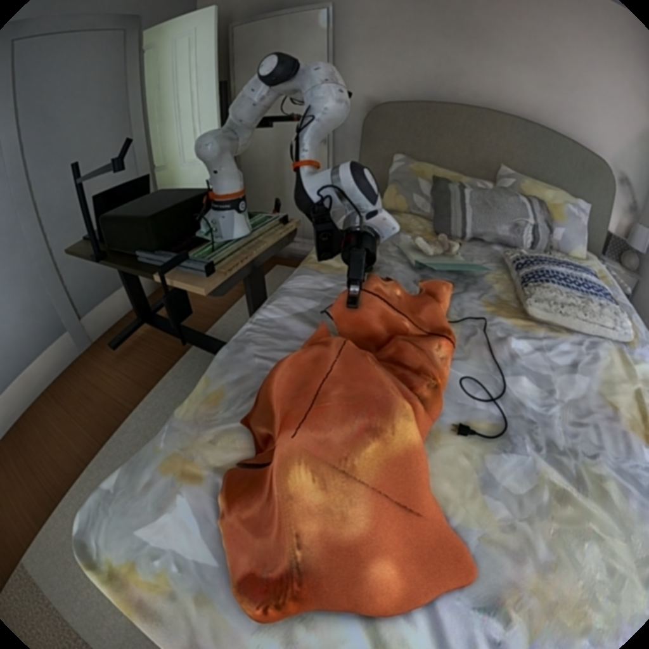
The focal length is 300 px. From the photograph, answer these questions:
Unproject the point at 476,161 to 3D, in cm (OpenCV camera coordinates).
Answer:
(89.4, -95.4, 143.9)

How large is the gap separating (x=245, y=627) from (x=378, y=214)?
73.2 cm

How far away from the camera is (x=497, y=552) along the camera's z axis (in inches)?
12.34

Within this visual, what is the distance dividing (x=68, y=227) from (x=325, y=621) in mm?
2114

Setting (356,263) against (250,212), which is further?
(250,212)

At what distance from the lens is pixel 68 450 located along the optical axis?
1.048 meters

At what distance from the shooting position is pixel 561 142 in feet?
3.806

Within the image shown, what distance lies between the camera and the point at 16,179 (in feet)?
2.774

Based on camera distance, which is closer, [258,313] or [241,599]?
[241,599]

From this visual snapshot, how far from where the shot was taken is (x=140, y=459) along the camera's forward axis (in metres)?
0.459

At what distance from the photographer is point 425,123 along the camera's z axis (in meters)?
1.444

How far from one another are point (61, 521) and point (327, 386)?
1444 mm

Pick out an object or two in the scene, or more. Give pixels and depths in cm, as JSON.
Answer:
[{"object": "orange blanket", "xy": [355, 509], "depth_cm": 31.4}, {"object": "white plush toy", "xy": [431, 246], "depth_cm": 102.3}, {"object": "teal book", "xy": [416, 261], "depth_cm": 100.3}, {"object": "grey striped pillow", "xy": [525, 226], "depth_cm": 113.8}]

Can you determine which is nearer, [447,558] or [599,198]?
[447,558]

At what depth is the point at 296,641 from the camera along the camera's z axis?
0.754ft

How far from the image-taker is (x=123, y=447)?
111.9 cm

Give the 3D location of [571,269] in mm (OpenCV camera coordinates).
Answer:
(935, -209, 859)

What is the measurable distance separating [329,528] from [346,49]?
7.497ft
